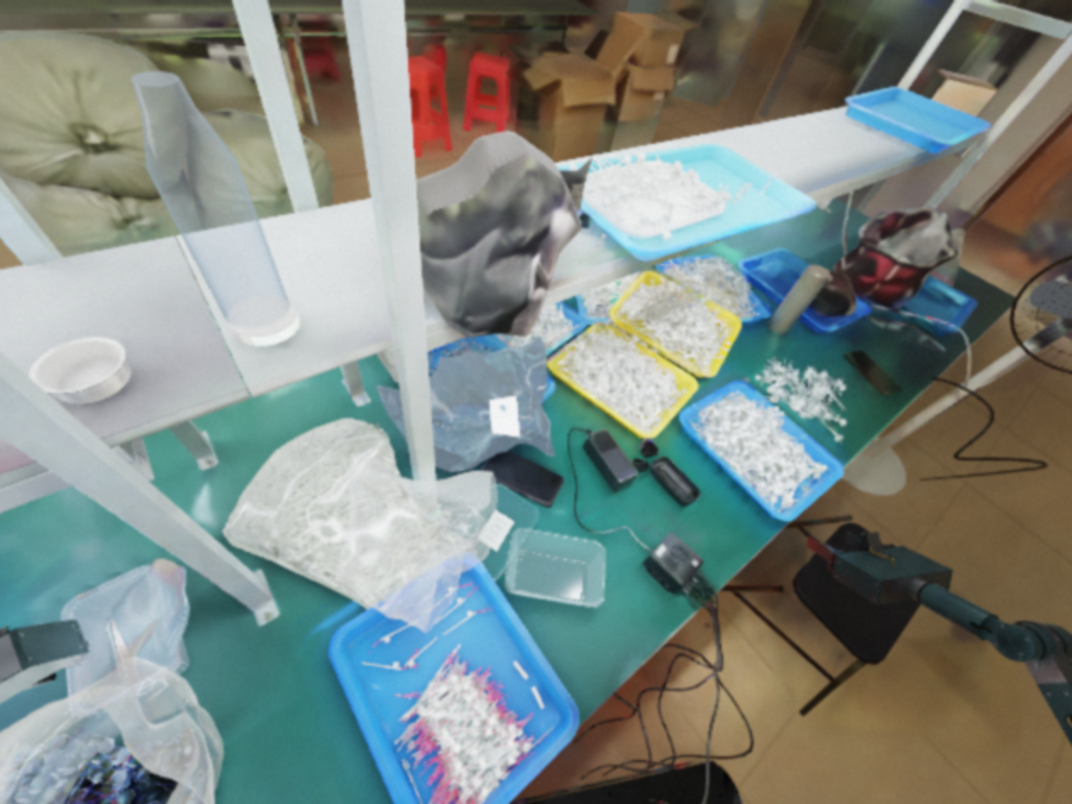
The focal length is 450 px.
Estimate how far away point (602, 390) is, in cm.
106.8
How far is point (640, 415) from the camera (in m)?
1.06
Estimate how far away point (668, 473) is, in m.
0.97
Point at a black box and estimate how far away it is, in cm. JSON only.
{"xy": [678, 562], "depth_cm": 81.6}
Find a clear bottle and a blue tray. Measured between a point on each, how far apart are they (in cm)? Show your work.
Clear bottle: pixel (212, 217), depth: about 38.4 cm
Blue tray: pixel (368, 699), depth: about 66.3 cm
Offset across the image: about 60.1 cm
Depth offset = 66.3 - 38.4 = 27.9 cm
Total distance = sqrt(offset across the image^2 + depth offset^2) = sqrt(60.1^2 + 27.9^2) = 66.3 cm
